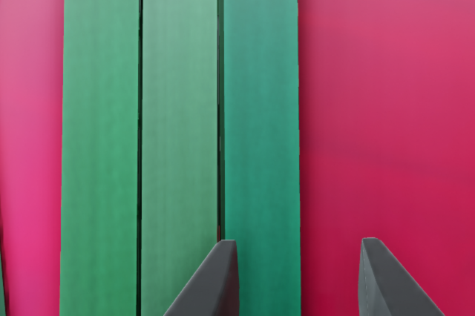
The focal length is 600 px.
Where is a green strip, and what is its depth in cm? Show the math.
Location: (85, 212)
Opposite edges: (63, 102), (138, 102)
Size in pixels = 138 − 63 = 75 px
Physical size ≈ 1.6 cm
Distance from the camera = focal length × physical size ÷ size in pixels = 600 × 1.6 ÷ 75 = 12.8 cm
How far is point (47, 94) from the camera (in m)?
0.140
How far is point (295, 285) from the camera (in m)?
0.126
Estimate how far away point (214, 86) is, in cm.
12.8
